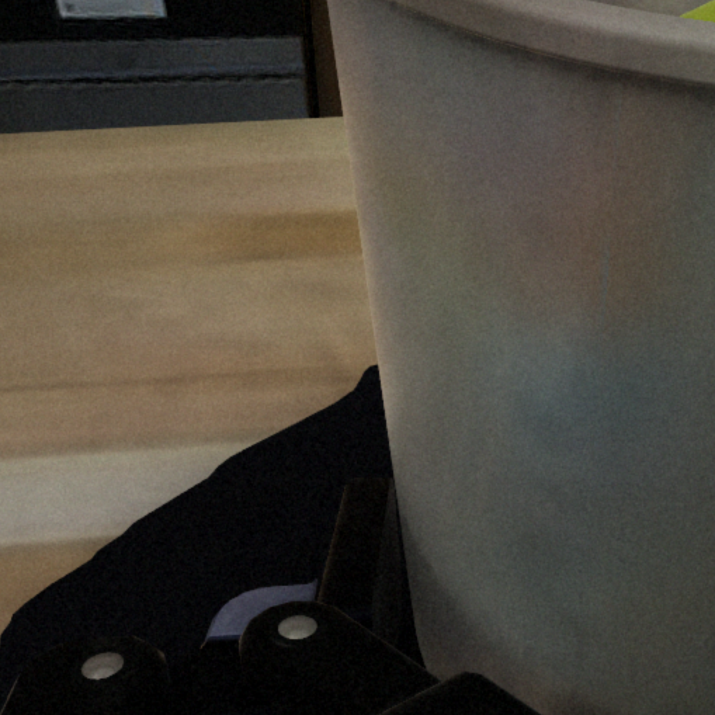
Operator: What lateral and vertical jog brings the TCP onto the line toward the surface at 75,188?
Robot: Left 6.1 inches / up 0.7 inches
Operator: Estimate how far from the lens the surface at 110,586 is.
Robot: 7.6 inches
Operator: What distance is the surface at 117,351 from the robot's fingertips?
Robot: 6.2 inches
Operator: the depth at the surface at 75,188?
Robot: 12.9 inches
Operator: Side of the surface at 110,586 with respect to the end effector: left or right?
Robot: Left
